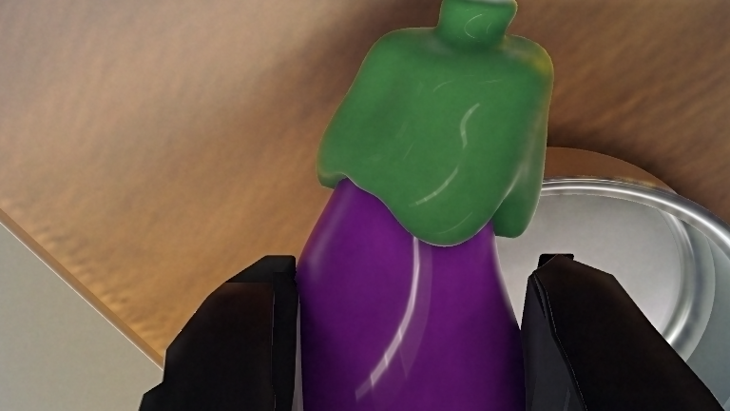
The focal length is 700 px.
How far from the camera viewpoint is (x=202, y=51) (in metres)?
0.146

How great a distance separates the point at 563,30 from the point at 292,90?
58 millimetres

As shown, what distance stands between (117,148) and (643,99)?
11.6 cm

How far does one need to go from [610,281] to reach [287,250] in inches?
3.66

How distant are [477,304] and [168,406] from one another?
3.8 centimetres

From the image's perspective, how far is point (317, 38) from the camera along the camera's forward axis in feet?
0.473

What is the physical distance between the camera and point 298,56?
14.6 centimetres

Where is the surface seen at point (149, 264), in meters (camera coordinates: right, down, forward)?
(-0.053, 0.015, 0.173)

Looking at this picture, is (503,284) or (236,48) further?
(236,48)

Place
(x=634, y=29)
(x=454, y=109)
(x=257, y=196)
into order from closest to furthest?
1. (x=454, y=109)
2. (x=634, y=29)
3. (x=257, y=196)

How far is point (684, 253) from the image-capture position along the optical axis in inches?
6.62

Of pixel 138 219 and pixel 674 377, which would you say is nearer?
pixel 674 377

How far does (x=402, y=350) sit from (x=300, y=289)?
0.017 metres

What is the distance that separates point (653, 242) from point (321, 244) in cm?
10.6

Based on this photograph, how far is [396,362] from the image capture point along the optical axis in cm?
8.7

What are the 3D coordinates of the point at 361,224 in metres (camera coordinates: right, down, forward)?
(0.000, 0.002, 0.086)

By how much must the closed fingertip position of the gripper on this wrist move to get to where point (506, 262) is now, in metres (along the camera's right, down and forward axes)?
(0.027, -0.003, 0.064)

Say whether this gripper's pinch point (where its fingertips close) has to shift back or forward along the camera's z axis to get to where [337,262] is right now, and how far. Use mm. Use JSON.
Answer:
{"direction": "back", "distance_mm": 18}

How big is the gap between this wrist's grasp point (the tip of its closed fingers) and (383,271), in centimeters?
2.4

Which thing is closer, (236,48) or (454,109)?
(454,109)

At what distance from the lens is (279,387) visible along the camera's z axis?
0.077m

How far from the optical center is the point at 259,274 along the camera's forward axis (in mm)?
97

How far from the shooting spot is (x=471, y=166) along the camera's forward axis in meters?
0.076

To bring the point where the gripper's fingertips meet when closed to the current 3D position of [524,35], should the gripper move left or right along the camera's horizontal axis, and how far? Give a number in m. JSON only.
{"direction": "right", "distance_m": 0.026}

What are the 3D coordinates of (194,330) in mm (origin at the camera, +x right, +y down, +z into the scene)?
(-20, 15, 84)

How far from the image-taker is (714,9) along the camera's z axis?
0.140 m

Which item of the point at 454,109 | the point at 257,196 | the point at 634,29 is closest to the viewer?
the point at 454,109
